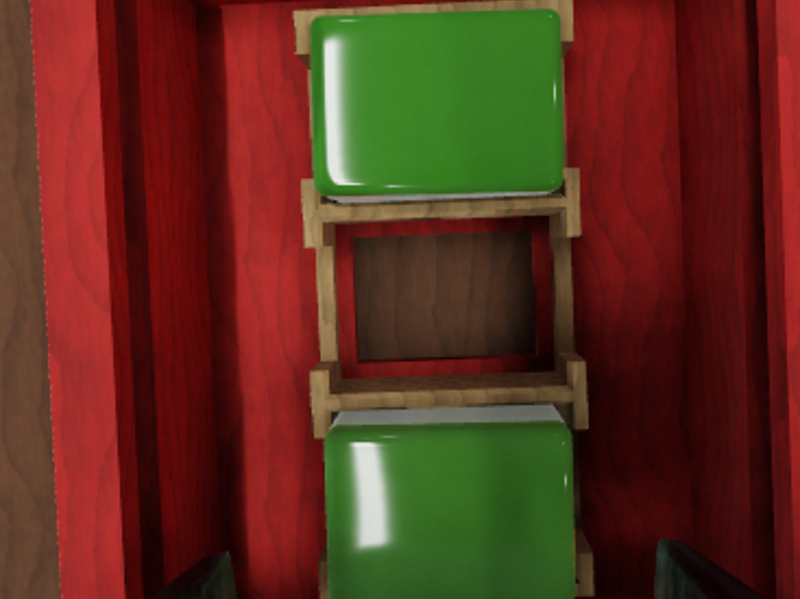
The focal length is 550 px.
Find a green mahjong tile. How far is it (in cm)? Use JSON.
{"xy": [493, 539], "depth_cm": 11.3}
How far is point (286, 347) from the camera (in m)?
0.140
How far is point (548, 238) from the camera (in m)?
0.138
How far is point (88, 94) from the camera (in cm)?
9.8
